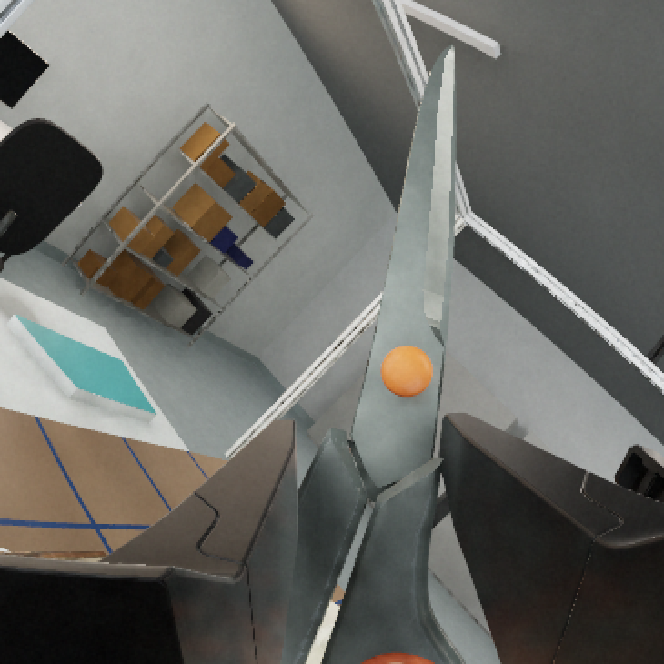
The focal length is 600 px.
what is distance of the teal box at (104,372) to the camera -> 1.44 metres
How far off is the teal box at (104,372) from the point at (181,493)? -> 0.47 metres
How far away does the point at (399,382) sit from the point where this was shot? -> 0.11 metres
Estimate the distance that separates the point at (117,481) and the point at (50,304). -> 0.82 metres
